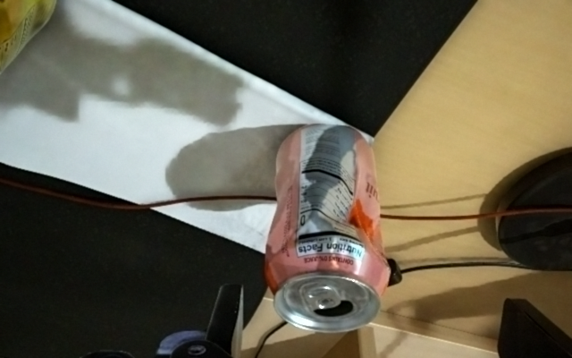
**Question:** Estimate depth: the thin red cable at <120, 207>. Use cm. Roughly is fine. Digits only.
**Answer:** 35

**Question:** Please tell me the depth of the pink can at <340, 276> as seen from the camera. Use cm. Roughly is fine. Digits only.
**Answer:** 21

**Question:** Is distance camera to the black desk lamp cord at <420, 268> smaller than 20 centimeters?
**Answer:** nope

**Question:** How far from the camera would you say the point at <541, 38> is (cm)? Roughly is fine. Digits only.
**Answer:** 26

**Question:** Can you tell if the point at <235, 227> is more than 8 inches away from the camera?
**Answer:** yep

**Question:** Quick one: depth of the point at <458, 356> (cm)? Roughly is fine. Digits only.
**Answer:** 49

